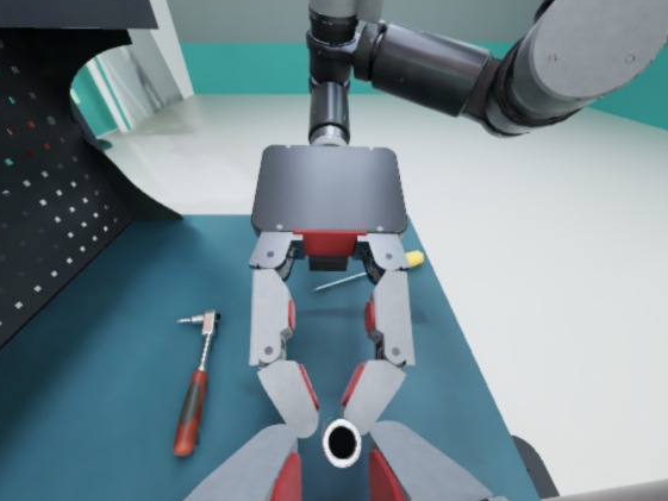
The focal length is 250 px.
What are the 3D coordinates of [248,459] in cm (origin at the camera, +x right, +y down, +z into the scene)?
(-3.5, 8.5, 9.7)

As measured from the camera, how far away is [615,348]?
1.270m

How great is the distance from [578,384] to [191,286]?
1587mm

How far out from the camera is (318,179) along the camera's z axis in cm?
25.2

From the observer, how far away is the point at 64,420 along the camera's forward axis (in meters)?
0.308

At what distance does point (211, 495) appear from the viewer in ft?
0.264

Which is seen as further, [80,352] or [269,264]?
[80,352]

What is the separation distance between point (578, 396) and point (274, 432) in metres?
1.537

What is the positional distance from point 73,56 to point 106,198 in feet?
0.894

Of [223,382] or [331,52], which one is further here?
[223,382]

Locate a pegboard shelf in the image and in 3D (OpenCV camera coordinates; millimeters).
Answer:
[43,51], at (-514, -349, 432)

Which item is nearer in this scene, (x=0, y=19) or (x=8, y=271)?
(x=0, y=19)

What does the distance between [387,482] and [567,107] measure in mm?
270

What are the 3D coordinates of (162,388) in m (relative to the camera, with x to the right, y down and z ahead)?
(-0.247, 0.197, 0.342)

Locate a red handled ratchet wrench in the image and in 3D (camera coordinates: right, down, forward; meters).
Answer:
(189, 432), at (-0.173, 0.217, 0.285)

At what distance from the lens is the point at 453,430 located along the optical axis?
31.8 centimetres

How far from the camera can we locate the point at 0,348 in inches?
14.82

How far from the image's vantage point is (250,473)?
0.296 feet

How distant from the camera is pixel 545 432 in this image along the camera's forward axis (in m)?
0.983
